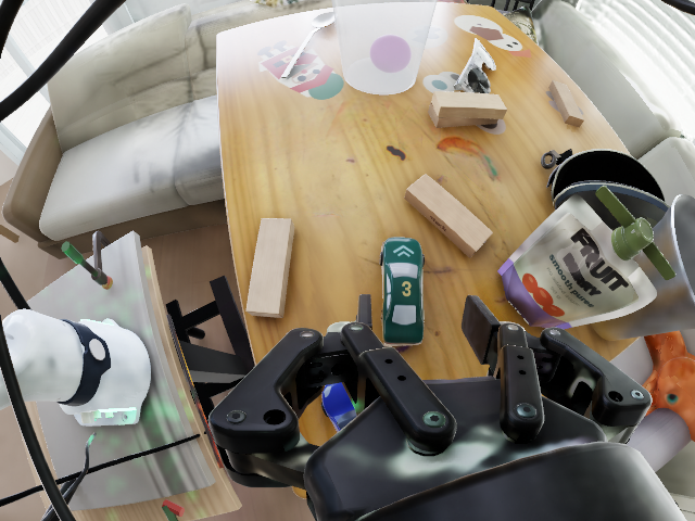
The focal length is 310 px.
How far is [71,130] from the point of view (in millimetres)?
1111

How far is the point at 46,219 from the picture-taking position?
1000 mm

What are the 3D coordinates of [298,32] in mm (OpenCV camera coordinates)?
(-73, -338, 376)

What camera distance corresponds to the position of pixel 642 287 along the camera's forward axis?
0.120m

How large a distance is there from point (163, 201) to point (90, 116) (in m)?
0.783

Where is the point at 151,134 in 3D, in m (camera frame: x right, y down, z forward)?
(-0.861, -0.556, 1.118)

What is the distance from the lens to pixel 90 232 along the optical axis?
1.162 metres

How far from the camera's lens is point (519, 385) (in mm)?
75

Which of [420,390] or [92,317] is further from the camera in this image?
[92,317]

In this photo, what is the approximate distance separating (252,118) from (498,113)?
25.9 cm

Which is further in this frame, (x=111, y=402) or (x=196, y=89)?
(x=196, y=89)

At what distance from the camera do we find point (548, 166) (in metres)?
0.262

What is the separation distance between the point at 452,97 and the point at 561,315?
0.733ft

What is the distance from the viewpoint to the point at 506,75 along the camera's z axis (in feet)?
1.095

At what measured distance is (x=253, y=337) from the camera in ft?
0.727

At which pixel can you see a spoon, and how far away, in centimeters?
(329, 20), 38.3 centimeters

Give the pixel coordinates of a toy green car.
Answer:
[406,274]

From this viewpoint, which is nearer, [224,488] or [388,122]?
[388,122]

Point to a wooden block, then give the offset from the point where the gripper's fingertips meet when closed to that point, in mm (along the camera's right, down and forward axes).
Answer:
(454, 123), offset (71, -167, 121)
